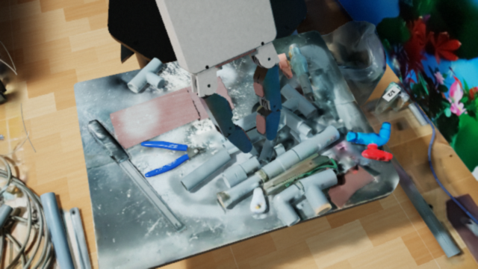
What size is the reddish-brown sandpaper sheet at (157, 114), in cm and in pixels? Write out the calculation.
Real span: about 16.4 cm
Endpoints: (115, 132), (192, 101)
Apparent span = sqrt((192 - 115)^2 + (132 - 101)^2) = 83 px
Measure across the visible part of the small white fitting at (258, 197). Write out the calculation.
Real span: about 4.6 cm
Endpoints: (258, 187), (258, 213)
Apparent span = 213 - 187 = 26 px
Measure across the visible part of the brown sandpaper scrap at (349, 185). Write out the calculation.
Real span: about 4.3 cm
Endpoints: (339, 174), (355, 192)
Apparent span = sqrt((355 - 339)^2 + (192 - 174)^2) = 24 px
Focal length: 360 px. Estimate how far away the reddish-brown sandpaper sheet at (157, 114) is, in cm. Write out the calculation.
Depth = focal length * real span / apparent span = 360 * 16.4 / 83 = 71.1 cm
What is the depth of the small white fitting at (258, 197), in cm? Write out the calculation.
Depth = focal length * real span / apparent span = 360 * 4.6 / 26 = 63.7 cm
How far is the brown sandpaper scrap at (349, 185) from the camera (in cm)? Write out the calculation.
Depth = focal length * real span / apparent span = 360 * 4.3 / 24 = 64.5 cm
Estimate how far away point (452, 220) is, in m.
0.926
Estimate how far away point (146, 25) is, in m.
0.916
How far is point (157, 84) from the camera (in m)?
0.755
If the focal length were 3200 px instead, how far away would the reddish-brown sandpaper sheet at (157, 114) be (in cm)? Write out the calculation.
Depth = focal length * real span / apparent span = 3200 * 16.4 / 83 = 632.3 cm
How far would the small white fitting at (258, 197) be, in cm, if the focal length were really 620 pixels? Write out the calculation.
Depth = focal length * real span / apparent span = 620 * 4.6 / 26 = 109.7 cm
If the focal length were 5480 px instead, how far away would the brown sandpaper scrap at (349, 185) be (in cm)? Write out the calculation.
Depth = focal length * real span / apparent span = 5480 * 4.3 / 24 = 981.8 cm
